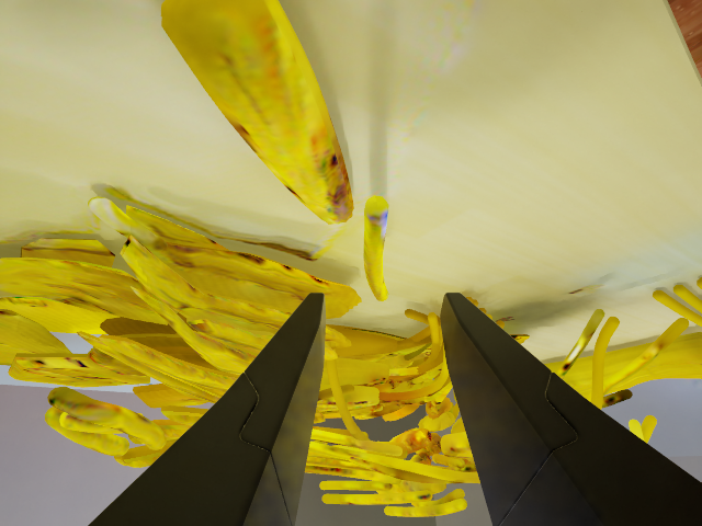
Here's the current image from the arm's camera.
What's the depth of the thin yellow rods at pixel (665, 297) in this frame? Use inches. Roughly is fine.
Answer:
roughly 11 in
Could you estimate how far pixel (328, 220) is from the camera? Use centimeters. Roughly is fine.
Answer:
roughly 17 cm
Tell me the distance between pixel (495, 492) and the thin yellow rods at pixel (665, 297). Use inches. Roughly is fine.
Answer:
roughly 10 in
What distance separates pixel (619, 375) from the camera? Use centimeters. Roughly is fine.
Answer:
roughly 26 cm
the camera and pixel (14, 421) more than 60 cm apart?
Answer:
yep
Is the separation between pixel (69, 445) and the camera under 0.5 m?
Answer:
nope
